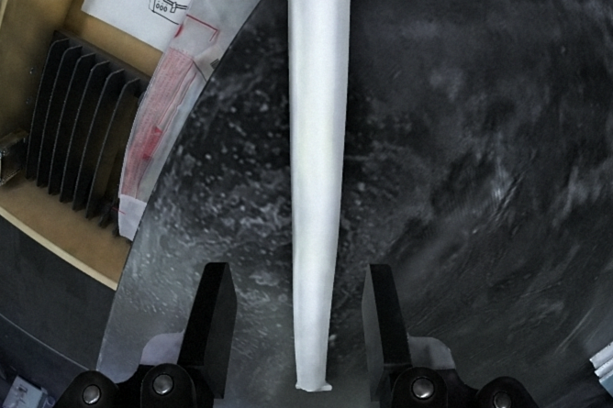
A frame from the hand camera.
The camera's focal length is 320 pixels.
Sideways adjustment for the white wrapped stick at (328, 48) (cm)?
Right: 0.9 centimetres.
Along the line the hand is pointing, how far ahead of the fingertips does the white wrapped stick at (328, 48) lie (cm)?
Approximately 1.5 centimetres.
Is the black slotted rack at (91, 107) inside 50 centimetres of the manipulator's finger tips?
Yep.
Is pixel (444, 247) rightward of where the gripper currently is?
Yep.
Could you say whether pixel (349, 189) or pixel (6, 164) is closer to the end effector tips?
Pixel (349, 189).
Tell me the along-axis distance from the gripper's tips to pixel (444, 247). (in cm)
Approximately 2.5 centimetres.
